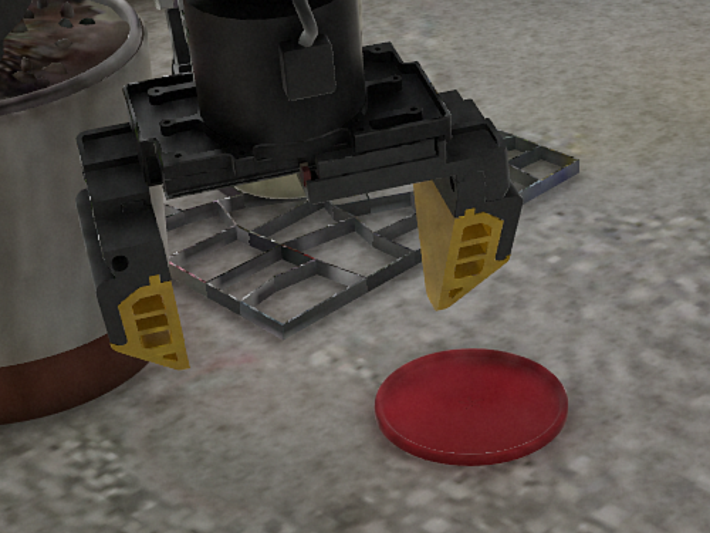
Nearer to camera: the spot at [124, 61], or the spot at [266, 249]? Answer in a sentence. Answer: The spot at [124, 61] is nearer.
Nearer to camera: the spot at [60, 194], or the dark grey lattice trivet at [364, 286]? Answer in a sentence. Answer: The spot at [60, 194] is nearer.
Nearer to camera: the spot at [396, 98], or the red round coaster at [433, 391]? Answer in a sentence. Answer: The spot at [396, 98] is nearer.
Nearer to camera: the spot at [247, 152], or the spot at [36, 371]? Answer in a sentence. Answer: The spot at [247, 152] is nearer.
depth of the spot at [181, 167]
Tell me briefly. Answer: Roughly 0.543 m.
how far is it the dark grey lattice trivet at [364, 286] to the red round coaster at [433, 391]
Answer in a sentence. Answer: I'd say 0.099 m.
